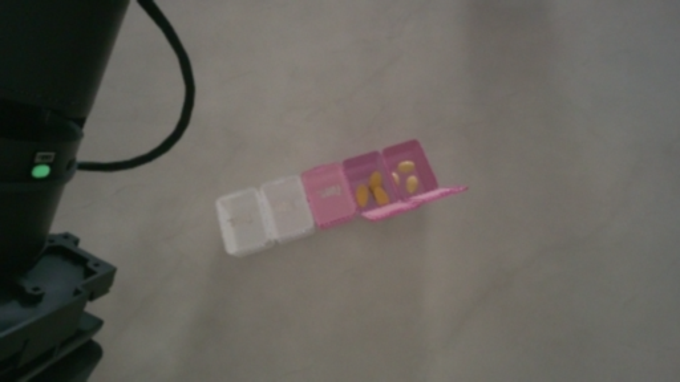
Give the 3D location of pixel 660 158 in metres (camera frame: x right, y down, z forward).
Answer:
(0.243, -0.025, 0.247)

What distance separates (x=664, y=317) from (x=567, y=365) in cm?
7.5

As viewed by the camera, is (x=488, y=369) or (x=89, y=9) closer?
(x=89, y=9)

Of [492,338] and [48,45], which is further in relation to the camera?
[492,338]

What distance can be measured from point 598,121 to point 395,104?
6.32 inches

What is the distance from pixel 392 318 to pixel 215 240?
0.426 ft

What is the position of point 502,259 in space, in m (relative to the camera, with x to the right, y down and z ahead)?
(0.111, 0.047, 0.223)

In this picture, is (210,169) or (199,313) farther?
(210,169)

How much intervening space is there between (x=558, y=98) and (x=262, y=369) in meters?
0.297

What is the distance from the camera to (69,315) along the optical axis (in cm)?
10.6

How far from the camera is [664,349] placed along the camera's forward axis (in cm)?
20.6

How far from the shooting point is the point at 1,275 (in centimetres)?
10.2

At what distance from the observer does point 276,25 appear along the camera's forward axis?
28.5cm

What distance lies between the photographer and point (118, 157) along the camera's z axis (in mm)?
245

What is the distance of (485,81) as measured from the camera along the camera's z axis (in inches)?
10.57

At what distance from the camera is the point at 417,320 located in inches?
8.27

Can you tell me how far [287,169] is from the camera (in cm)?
24.3

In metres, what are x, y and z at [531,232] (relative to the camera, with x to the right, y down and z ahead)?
(0.135, 0.029, 0.229)

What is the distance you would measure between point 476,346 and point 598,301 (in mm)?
88

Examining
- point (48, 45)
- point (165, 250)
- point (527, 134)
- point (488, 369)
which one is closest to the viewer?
point (48, 45)

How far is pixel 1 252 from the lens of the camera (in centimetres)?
9.9

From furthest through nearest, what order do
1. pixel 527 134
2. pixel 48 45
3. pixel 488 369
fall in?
1. pixel 527 134
2. pixel 488 369
3. pixel 48 45

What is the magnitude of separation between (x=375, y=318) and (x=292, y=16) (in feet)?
0.847
